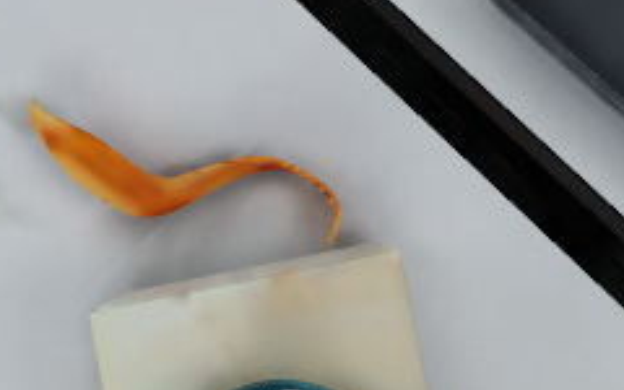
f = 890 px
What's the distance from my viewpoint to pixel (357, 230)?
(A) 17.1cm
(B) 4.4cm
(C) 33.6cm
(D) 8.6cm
(C) 33.6cm
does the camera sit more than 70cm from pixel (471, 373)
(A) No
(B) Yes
(A) No
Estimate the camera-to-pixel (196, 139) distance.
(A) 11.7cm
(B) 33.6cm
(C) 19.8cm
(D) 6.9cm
(B) 33.6cm
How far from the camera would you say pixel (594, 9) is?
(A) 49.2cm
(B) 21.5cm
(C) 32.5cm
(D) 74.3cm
(C) 32.5cm
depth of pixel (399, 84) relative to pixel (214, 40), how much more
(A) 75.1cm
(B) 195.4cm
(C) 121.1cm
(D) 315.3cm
(A) 75.1cm
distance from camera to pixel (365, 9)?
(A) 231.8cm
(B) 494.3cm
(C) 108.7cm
(C) 108.7cm
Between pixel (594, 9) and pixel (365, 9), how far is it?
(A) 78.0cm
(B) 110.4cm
(A) 78.0cm
